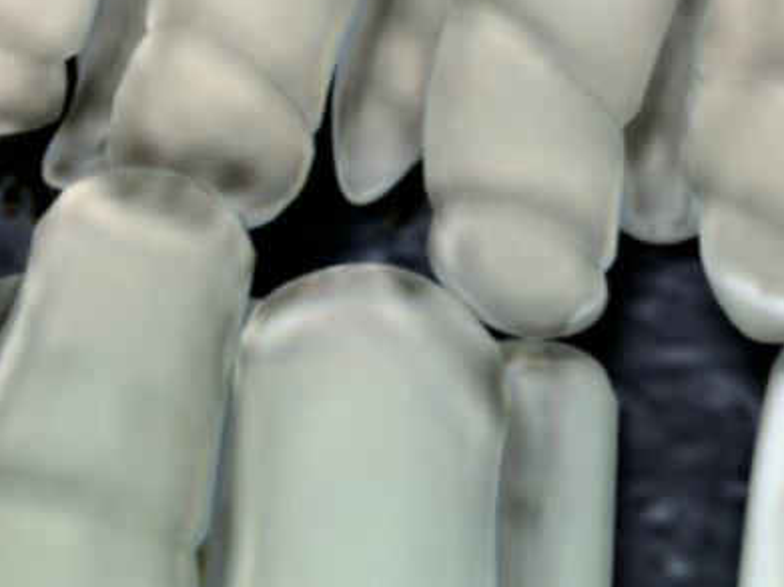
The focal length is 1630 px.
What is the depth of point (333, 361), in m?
0.14
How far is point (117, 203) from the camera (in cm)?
14.6
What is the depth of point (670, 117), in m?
0.17
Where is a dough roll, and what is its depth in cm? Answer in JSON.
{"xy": [355, 373], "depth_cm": 14.0}
